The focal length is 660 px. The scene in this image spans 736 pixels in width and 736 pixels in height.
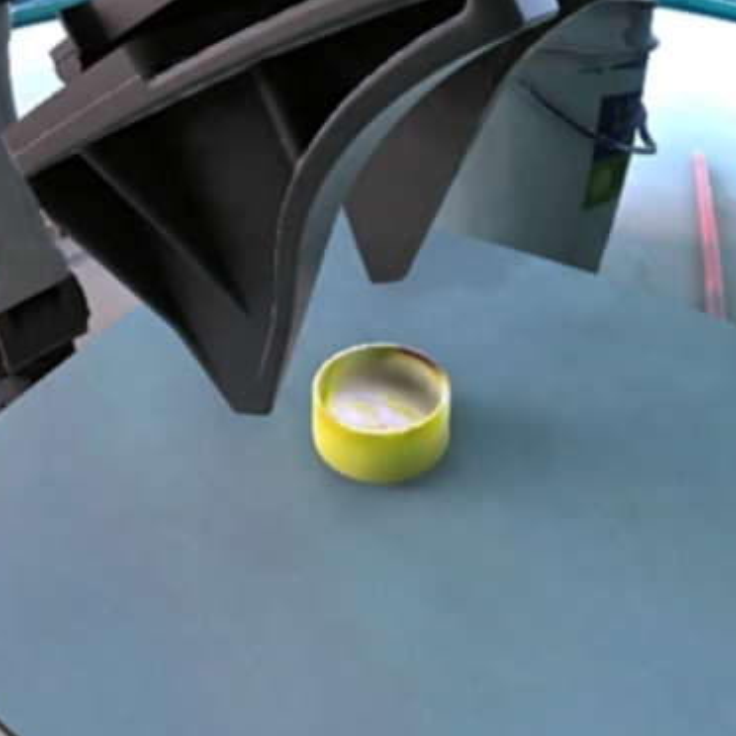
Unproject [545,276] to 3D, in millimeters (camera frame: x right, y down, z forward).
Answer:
(71, -37, 255)

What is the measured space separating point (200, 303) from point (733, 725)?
155mm

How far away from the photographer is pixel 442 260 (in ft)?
0.861

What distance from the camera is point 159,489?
169mm

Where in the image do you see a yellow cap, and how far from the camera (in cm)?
[400, 410], 19.0 cm

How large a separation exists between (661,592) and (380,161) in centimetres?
13.7

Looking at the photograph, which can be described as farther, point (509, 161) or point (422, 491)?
point (509, 161)

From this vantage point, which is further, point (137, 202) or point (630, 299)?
point (630, 299)

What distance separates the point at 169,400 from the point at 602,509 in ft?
0.432

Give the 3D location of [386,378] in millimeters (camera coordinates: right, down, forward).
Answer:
(6, 3, 196)

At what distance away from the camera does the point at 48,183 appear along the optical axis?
116mm

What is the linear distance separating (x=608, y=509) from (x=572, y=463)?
1.8 centimetres

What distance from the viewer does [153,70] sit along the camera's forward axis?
84mm

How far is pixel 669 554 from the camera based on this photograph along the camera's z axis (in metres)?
0.156

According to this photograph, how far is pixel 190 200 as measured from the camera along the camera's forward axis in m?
0.119

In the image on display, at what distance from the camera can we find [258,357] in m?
0.140

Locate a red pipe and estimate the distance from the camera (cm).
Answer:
(709, 226), 76.7 cm

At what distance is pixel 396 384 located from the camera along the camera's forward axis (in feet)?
0.647
